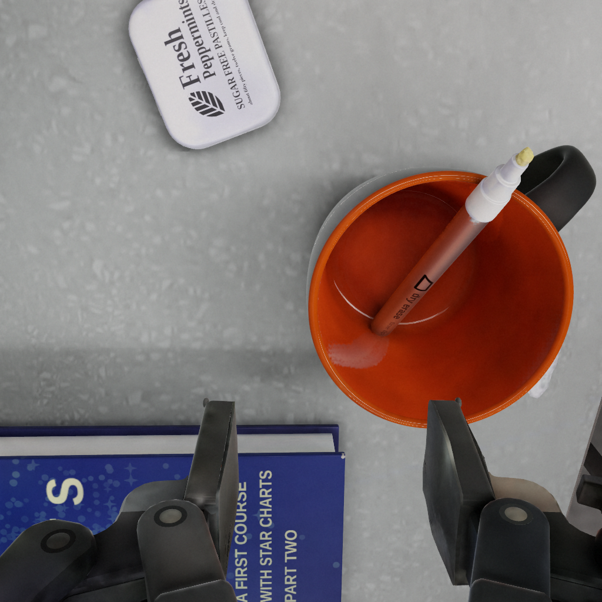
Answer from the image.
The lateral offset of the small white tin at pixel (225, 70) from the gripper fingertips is 4 cm to the left.
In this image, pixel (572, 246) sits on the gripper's right.
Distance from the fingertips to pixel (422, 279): 10 cm.
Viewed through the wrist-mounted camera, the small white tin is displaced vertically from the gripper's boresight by 8 cm up.
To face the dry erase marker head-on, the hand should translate 5 cm to the right and 4 cm up.
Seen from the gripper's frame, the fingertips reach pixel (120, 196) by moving 9 cm to the left, 2 cm up and 15 cm forward.
